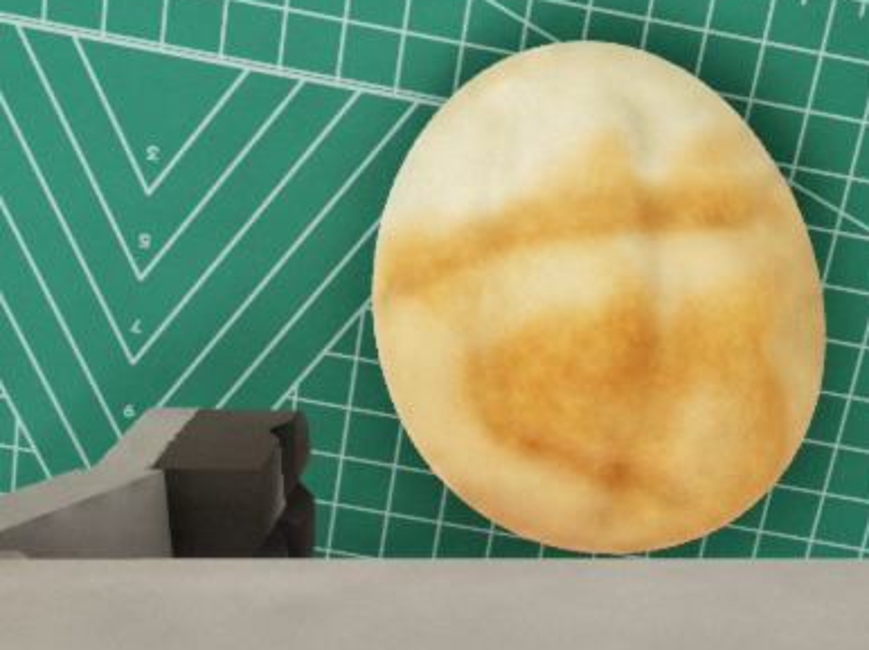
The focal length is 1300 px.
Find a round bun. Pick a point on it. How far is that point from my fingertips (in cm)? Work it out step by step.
Where the fingertips would meet: pixel (700, 471), depth ≈ 13.1 cm
Round bun: pixel (545, 340), depth ≈ 18.7 cm
Forward = object depth - fingertip depth = 18.7 - 13.1 = 5.6 cm
Right of the fingertips ≈ -1.8 cm
Down from the fingertips ≈ -1.0 cm
Total distance = √(forward² + right² + down²) = √(5.6² + (-1.8)² + (-1.0)²) = 6.0 cm
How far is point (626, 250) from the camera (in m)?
0.19
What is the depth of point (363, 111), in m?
0.22
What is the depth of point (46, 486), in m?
0.11
